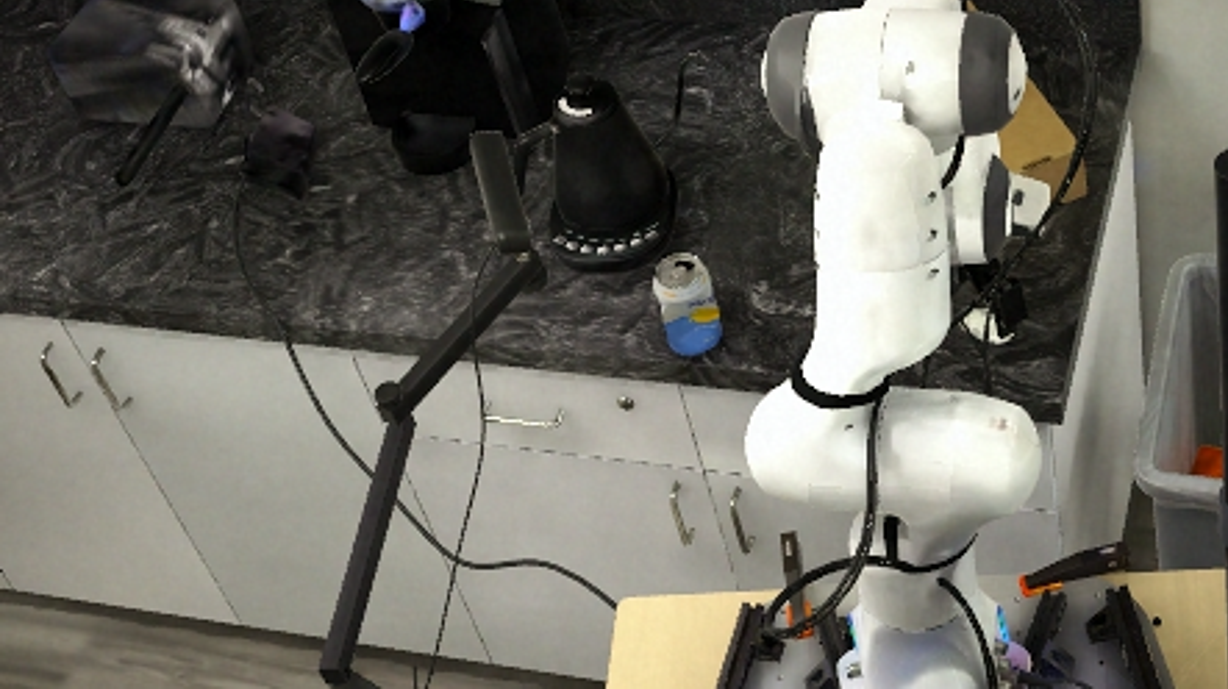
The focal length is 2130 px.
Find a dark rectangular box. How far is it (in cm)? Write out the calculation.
Pixel: (95, 54)
Edges: (75, 108), (240, 14)
Size in pixels = √((240 - 75)² + (108 - 14)²) = 190 px
Actual size ≈ 26.7 cm
Distance from the camera = focal length × actual size / size in pixels = 2130 × 26.7 / 190 = 299.3 cm
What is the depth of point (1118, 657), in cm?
208.9
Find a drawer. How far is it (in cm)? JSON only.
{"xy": [537, 418], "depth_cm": 267.6}
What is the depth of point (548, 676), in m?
3.27
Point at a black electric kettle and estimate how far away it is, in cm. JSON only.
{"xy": [590, 179], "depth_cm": 256.6}
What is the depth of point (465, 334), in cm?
214.9
